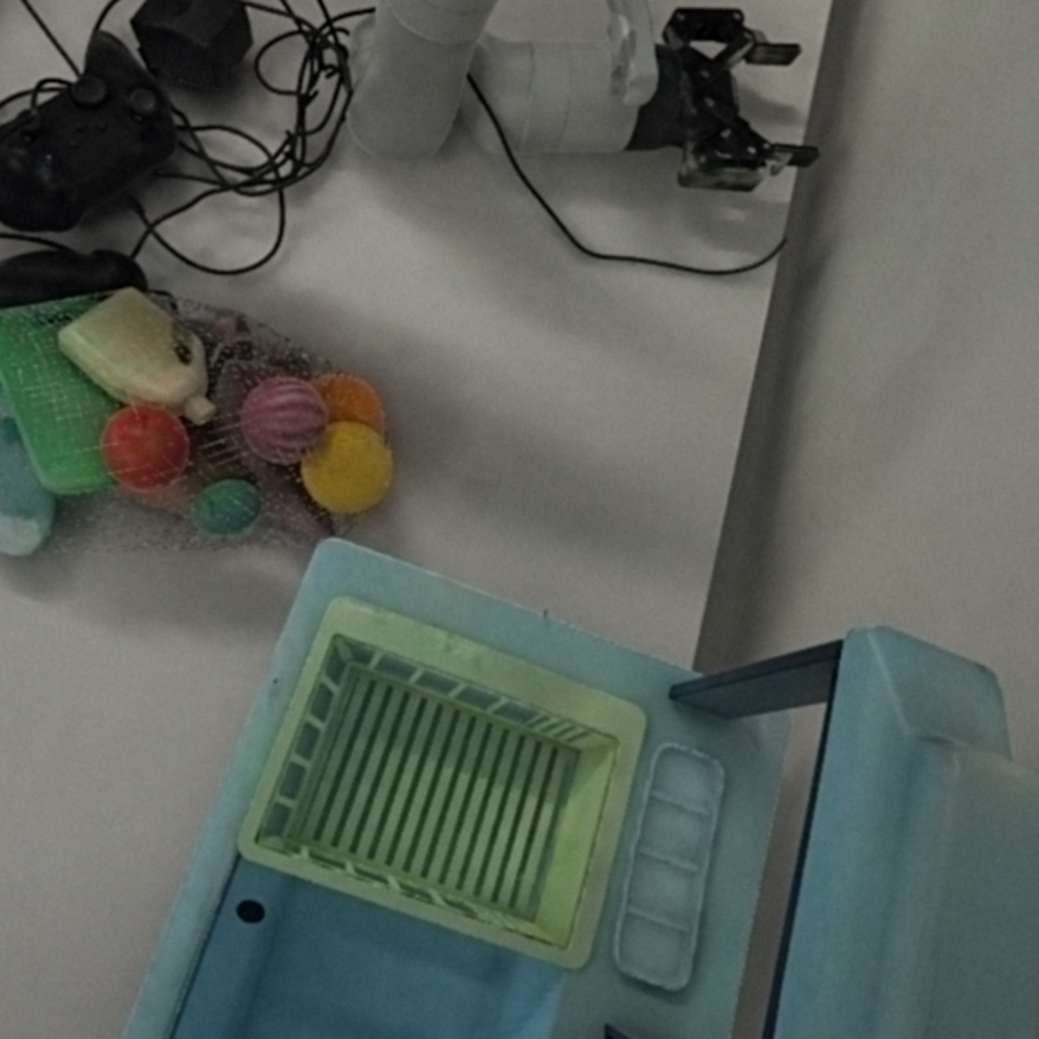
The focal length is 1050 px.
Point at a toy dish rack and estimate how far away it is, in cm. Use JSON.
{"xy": [580, 826], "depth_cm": 55.8}
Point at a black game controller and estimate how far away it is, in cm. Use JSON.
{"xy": [127, 123], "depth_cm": 67.8}
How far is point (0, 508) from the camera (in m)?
0.604
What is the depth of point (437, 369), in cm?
72.0
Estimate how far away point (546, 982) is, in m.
0.534
